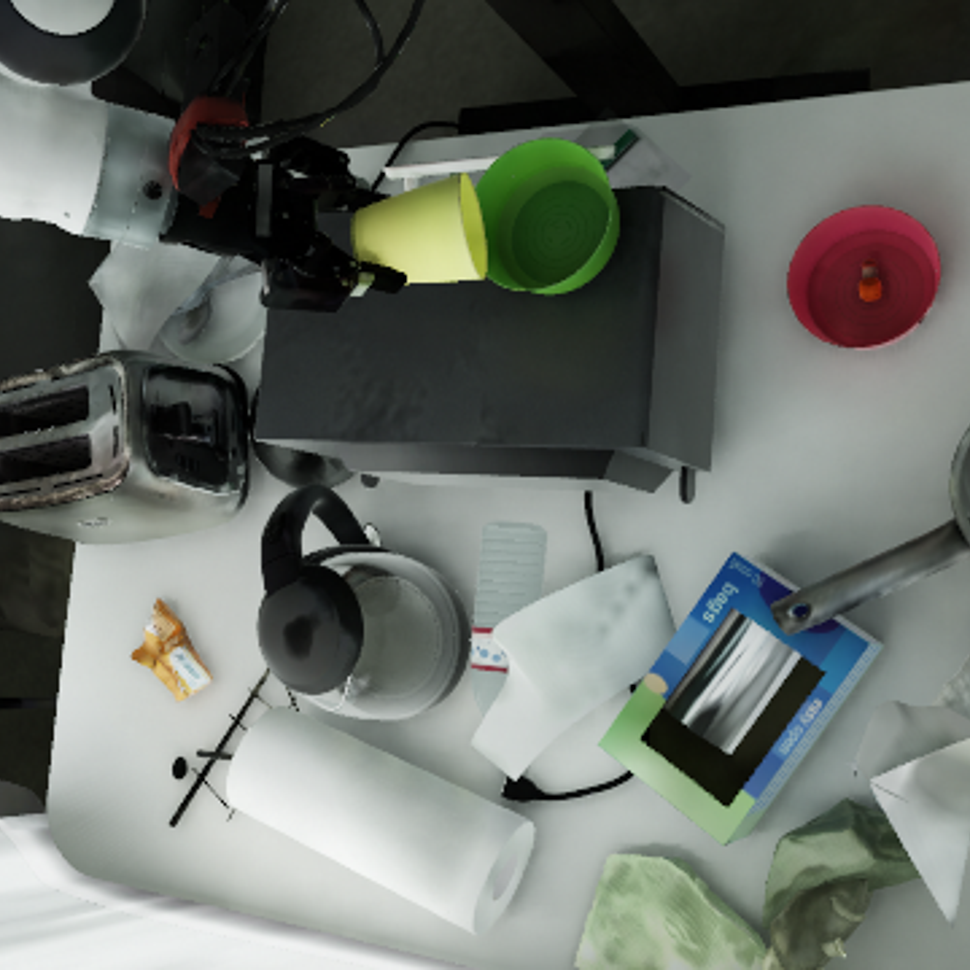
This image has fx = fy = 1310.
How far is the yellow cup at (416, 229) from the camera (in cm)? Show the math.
Physical size ≈ 6.4 cm
Opposite edges: (409, 191), (427, 282)
Apparent size = √((427 - 409)² + (282 - 191)²) = 93 px
Depth = focal length · physical size / apparent size = 1310 · 6.4 / 93 = 90.2 cm
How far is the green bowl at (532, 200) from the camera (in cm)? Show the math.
Physical size ≈ 12.3 cm
Opposite edges: (538, 137), (559, 293)
Apparent size = √((559 - 538)² + (293 - 137)²) = 157 px
Depth = focal length · physical size / apparent size = 1310 · 12.3 / 157 = 102.6 cm
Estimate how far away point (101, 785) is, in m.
1.43
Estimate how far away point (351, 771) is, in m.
1.18
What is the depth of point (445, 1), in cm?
224.5
